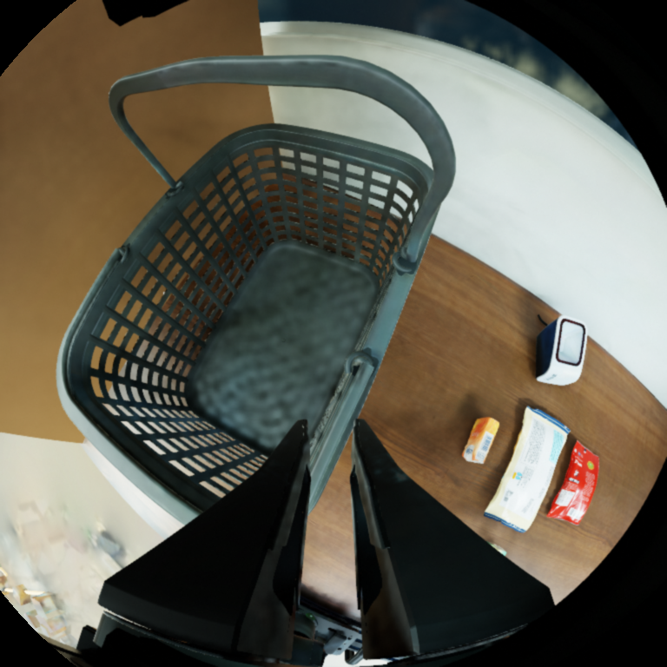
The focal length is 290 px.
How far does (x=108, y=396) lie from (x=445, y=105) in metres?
0.591

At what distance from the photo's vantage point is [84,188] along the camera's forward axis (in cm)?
25.5

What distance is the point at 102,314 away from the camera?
0.249 m

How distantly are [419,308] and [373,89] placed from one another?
454 mm

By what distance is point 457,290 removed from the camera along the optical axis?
53.3cm

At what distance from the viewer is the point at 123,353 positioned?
292 mm

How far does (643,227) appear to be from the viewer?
0.241m

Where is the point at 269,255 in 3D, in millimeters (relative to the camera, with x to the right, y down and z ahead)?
(-121, -147, 528)

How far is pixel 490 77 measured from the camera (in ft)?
0.785

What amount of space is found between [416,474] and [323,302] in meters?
0.330

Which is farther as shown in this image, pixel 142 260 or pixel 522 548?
pixel 522 548

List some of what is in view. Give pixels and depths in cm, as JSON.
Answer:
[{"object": "grey plastic basket", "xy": [274, 366], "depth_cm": 45.8}, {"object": "orange tissue pack", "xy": [479, 442], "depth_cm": 38.9}, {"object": "white barcode scanner", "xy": [556, 360], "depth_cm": 41.6}, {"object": "red snack bag", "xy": [577, 472], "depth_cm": 37.3}]

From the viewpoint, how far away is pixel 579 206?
30.9 centimetres

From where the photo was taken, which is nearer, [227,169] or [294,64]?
[294,64]

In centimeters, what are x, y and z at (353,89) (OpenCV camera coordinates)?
(0.9, -10.9, 9.7)

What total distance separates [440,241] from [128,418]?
62.5 centimetres

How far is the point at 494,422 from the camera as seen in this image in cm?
39.6

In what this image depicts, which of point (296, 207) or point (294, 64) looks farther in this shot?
point (296, 207)
